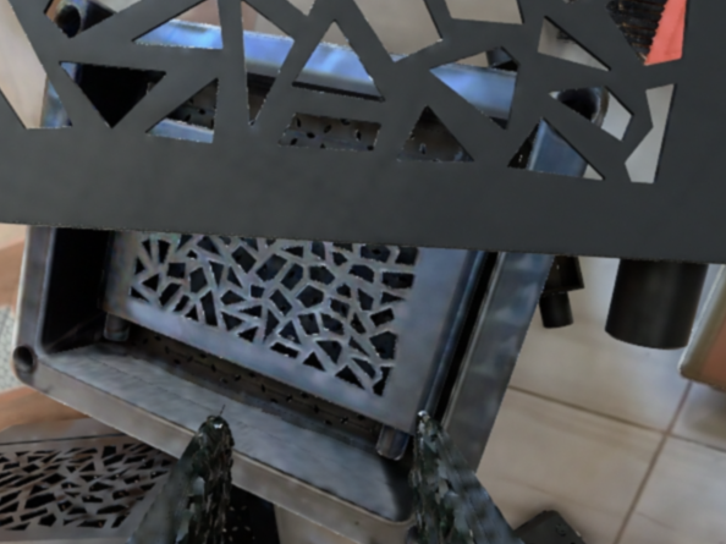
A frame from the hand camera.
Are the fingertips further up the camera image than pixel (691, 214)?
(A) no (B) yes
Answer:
A
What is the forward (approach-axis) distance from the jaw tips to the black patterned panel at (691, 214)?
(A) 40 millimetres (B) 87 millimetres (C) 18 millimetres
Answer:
A
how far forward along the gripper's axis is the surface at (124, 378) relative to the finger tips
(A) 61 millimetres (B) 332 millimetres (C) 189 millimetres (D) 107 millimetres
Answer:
C
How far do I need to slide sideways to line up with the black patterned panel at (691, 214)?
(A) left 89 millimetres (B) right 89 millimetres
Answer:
B
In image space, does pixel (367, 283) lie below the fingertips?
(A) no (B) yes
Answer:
A
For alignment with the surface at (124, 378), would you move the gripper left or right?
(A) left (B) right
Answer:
A
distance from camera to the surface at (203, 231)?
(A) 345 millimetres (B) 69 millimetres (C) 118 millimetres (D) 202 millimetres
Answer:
C
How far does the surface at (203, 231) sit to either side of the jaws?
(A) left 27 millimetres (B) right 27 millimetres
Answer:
A
